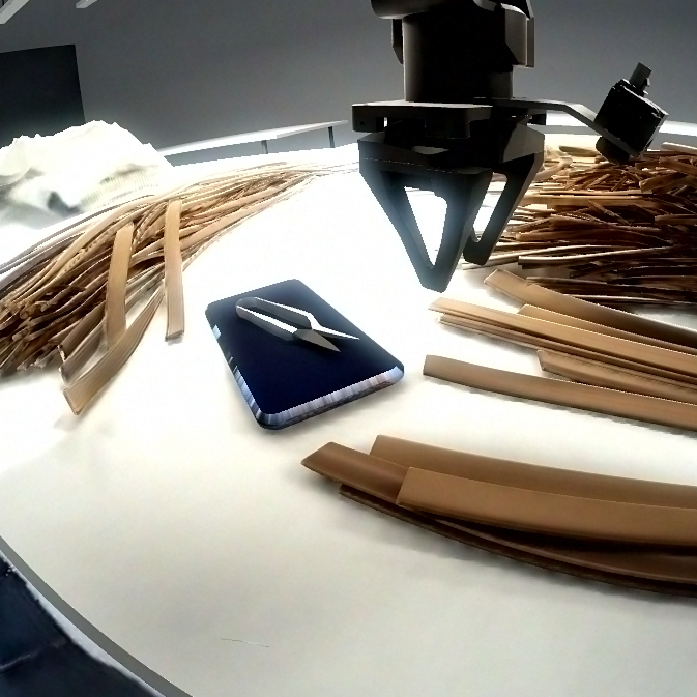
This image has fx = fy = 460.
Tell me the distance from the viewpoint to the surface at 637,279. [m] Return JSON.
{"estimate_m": 0.27}

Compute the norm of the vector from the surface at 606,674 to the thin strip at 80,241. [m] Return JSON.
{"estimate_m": 0.47}

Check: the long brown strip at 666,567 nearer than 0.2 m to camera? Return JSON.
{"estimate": true}

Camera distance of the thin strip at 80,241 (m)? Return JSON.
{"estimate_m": 0.37}

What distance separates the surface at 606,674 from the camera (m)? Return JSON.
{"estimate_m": 0.10}

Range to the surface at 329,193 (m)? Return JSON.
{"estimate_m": 0.72}

